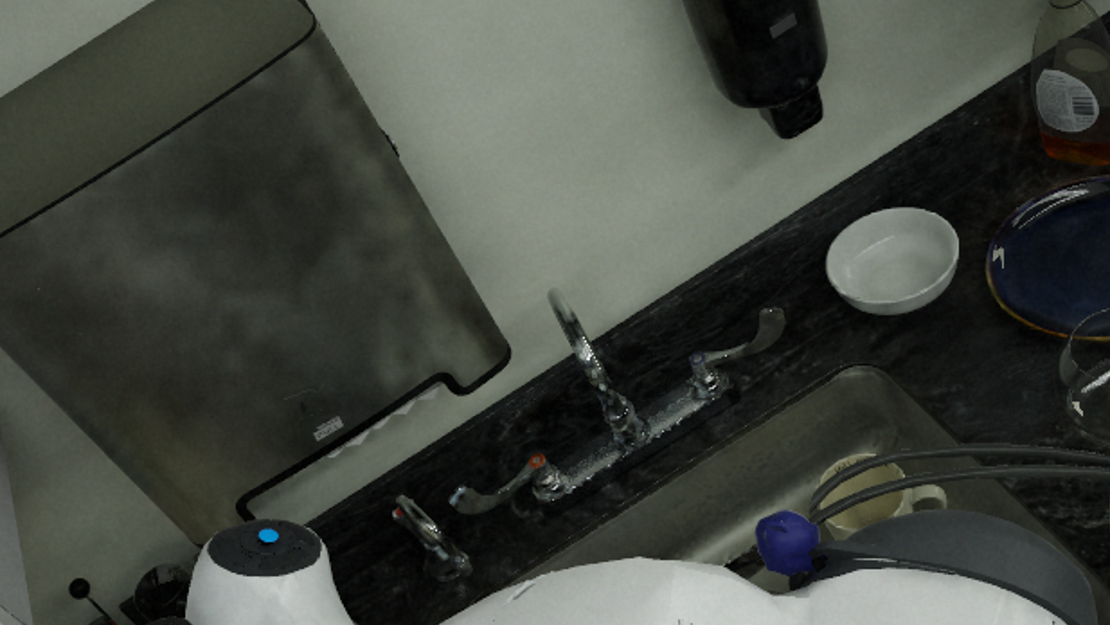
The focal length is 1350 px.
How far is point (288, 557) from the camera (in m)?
0.812
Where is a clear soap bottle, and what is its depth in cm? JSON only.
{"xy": [1074, 56], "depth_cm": 137.6}
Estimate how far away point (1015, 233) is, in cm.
143.4
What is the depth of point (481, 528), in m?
1.491
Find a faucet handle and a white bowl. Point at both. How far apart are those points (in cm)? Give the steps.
Faucet handle: pixel (772, 328), depth ≈ 139.5 cm
White bowl: pixel (887, 258), depth ≈ 149.4 cm
Difference in the image plane ≈ 17.0 cm
Depth difference = 149.4 - 139.5 = 9.9 cm
Distance = sqrt(difference in the image plane^2 + depth difference^2) = sqrt(17.0^2 + 9.9^2) = 19.7 cm
